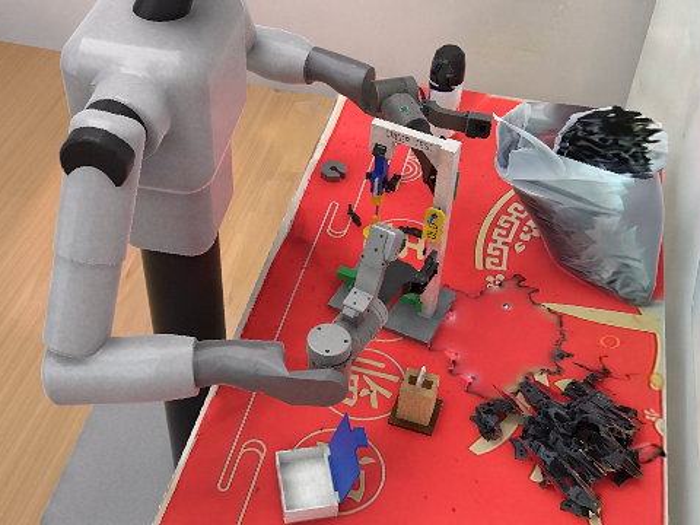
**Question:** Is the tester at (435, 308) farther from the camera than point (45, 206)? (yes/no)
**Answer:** No.

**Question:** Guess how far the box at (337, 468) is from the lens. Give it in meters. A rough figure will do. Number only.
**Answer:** 1.3

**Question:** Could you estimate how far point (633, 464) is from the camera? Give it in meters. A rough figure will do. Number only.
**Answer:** 1.3

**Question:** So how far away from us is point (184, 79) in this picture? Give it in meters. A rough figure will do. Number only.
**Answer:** 1.2

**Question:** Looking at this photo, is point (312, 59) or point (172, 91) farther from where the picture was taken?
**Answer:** point (312, 59)

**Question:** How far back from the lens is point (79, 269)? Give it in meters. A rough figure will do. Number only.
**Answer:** 1.1

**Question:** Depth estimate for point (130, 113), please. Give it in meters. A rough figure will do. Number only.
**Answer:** 1.1

